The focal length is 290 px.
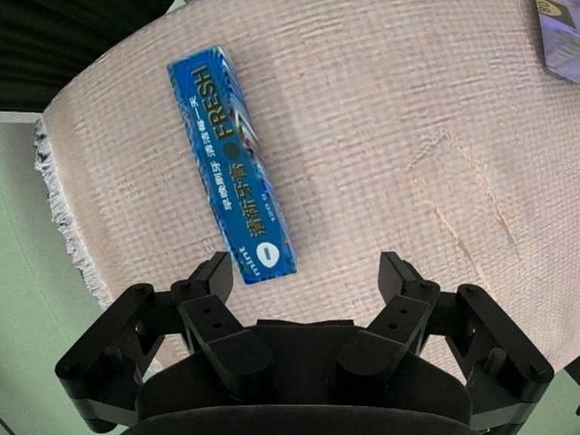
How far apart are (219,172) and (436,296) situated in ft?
0.63

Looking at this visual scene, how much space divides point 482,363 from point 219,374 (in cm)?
7.5

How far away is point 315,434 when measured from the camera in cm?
2.3

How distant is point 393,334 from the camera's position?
6.8cm

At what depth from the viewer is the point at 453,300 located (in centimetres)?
9.8

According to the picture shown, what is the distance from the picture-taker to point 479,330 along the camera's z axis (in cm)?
7.7

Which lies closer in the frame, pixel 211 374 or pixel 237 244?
pixel 211 374

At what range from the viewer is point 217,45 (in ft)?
0.68

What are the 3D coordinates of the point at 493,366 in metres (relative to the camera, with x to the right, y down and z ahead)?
(0.057, 0.042, 0.059)

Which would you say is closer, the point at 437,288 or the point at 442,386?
the point at 442,386

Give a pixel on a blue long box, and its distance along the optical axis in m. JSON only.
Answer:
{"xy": [235, 144], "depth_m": 0.228}

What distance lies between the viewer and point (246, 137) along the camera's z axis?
227 millimetres

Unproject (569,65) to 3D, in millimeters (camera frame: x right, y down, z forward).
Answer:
(312, -170, 183)

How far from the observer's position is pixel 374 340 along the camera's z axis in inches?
2.49

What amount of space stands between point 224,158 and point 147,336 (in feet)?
0.54

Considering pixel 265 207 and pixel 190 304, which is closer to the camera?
pixel 190 304

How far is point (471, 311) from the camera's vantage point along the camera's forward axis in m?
0.08
